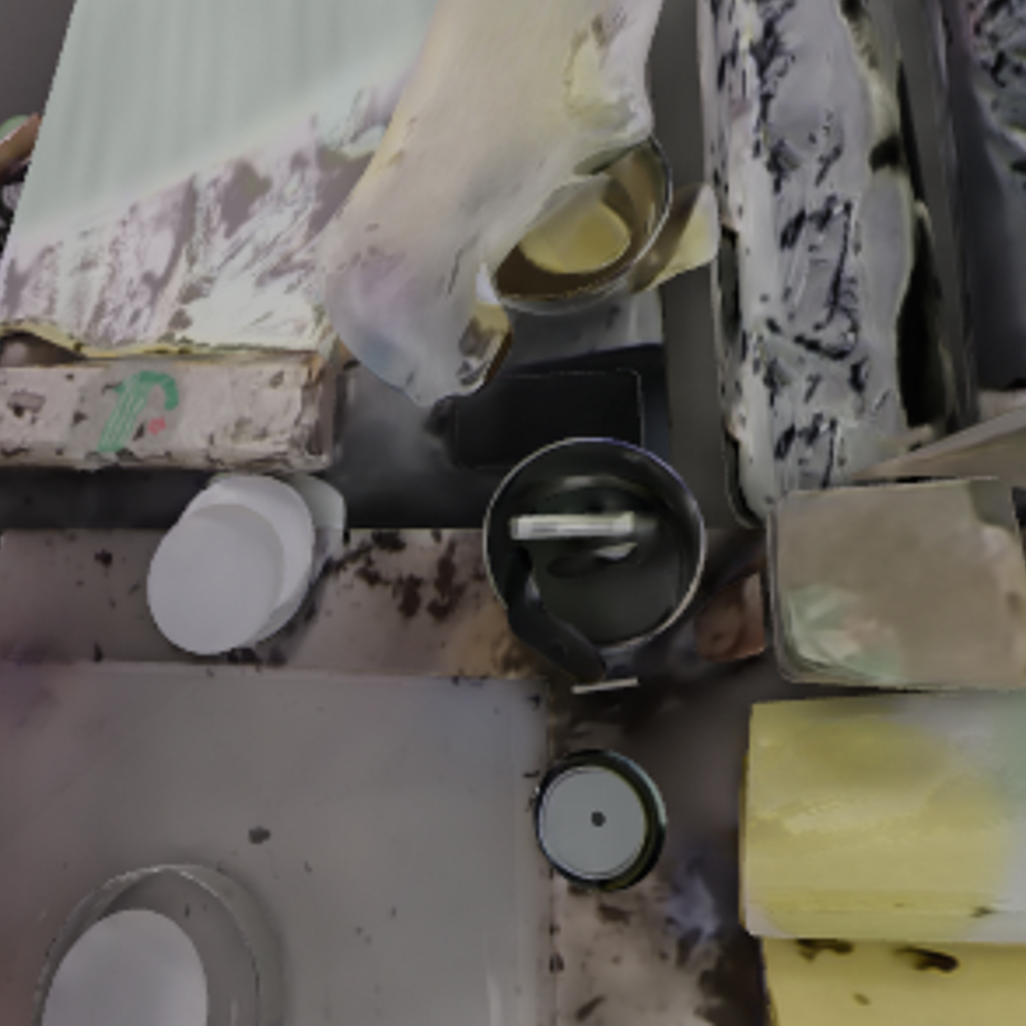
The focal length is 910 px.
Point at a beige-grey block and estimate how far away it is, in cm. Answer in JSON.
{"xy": [961, 576], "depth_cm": 62.7}
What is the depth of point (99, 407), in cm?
91.2
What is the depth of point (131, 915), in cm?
70.4
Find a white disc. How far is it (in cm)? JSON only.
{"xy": [225, 555], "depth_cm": 82.9}
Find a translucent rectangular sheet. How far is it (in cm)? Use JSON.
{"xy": [313, 793], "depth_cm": 73.8}
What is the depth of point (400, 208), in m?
0.85
